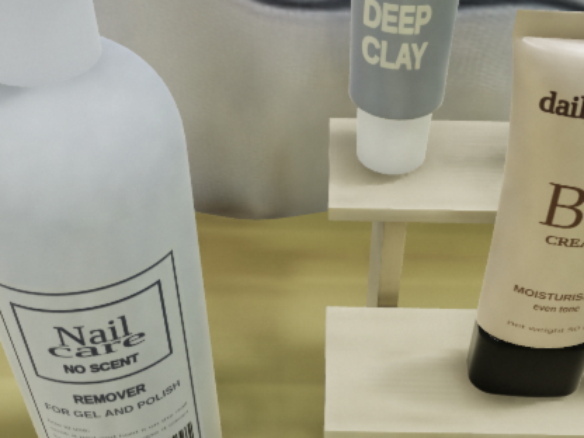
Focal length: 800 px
Q: How far is the tall white bottle at x=75, y=190 from the grey-blue cleanser tube at x=392, y=69? Roughly is fine. Spell it out.
A: Four inches.
Q: How far is pixel x=17, y=0 from pixel x=442, y=54? Roughly is fine. Spell it out.
A: Five inches.
Q: How far is pixel x=274, y=249 from pixel x=120, y=181? Roughly is fine. Spell it out.
A: Nine inches.
Q: How far is pixel x=563, y=355 from pixel x=267, y=437? Roughly is fine. Spell it out.
A: Six inches.
Q: Tell me the distance from the viewpoint to the tall white bottle at x=75, y=190. Roughly is fine. Spell it out.
A: Seven inches.
Q: Camera distance of the grey-blue cleanser tube at x=392, y=69? Roughly is fine. Spell it out.
A: Nine inches.
